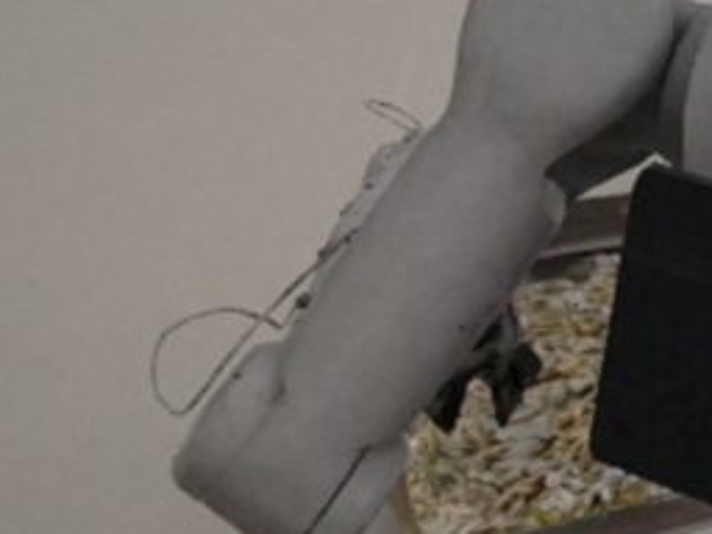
Question: How distant is point (326, 465) from point (468, 396) (feet)?
Answer: Approximately 1.9 ft.

Question: How distant is point (671, 376) from point (321, 443) (feet)?
Answer: Approximately 0.7 ft.

Question: How distant is point (271, 362) from point (593, 307) (feet)?
Answer: Approximately 2.1 ft.

Question: Which of these two is further from the camera: point (593, 307), point (321, 443)?
Answer: Point (593, 307).

Question: What's farther from the viewpoint: point (271, 362) or point (468, 396)?
Answer: Point (468, 396).

Question: How far from the camera would you say point (671, 376) is (feet)?
Answer: Approximately 4.4 ft.

